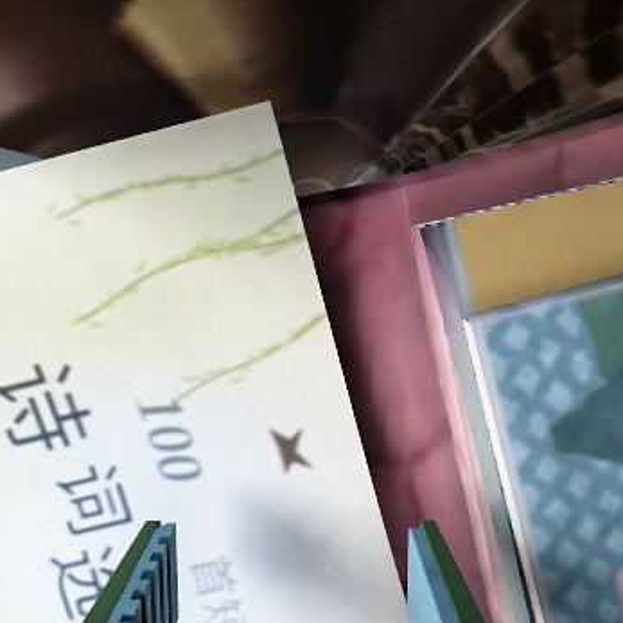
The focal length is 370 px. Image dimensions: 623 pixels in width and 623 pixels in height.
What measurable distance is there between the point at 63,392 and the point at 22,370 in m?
0.01

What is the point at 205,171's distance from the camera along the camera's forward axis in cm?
8.9

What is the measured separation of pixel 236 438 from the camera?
4.51 inches

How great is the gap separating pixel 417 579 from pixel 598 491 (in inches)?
1.85

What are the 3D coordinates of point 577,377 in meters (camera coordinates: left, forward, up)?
(-0.060, 0.086, -0.014)

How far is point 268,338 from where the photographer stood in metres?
0.11

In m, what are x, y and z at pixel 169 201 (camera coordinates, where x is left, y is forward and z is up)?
(0.037, 0.092, 0.029)

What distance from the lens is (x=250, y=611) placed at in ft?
0.41

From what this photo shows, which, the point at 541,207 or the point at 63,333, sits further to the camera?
the point at 63,333

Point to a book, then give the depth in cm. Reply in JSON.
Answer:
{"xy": [559, 232], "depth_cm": 8.2}

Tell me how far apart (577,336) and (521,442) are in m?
0.03

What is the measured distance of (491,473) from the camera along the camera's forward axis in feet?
0.34

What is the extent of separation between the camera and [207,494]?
11.9 cm

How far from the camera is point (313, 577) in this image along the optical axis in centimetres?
12.2

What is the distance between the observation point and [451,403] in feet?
0.39

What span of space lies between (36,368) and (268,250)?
2.97 inches
